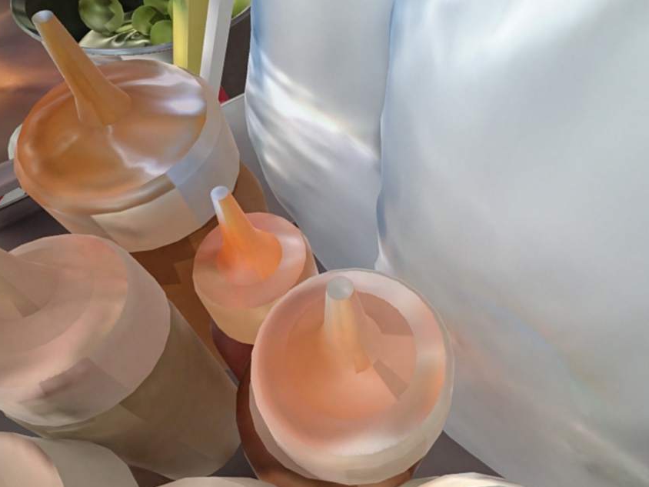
Prompt: Distance of the spot at pixel (125, 145) from the lens?
A. 0.386 metres
B. 0.132 metres
C. 0.226 metres
Response: B.

Prompt: How far is the orange sauce bottle @ (357, 423) from me, looking through this camera?
A. 0.183 metres
B. 0.094 metres
Response: B.

Prompt: At what distance from the camera does the spot at pixel (480, 351) appear?
A. 0.411 metres
B. 0.154 metres
C. 0.252 metres
D. 0.670 metres
Response: B.

Prompt: Which is nearer in depth, the spot at pixel (486, 192) or the spot at pixel (541, 121)?
A. the spot at pixel (486, 192)
B. the spot at pixel (541, 121)
Response: B.

